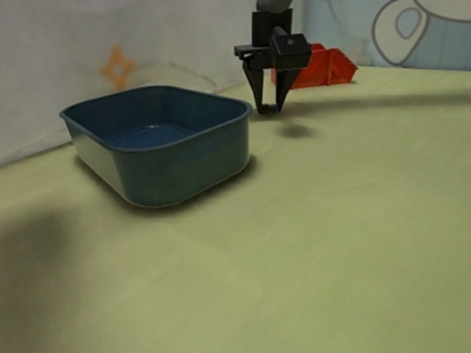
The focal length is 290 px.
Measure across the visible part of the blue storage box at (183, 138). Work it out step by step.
Physical size ≈ 19.5 cm
Endpoints: (86, 163), (249, 122)
Size in pixels = √((249 − 86)² + (163 − 122)²) = 168 px
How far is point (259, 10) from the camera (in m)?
0.411
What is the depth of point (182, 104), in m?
0.426
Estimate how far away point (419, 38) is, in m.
0.617
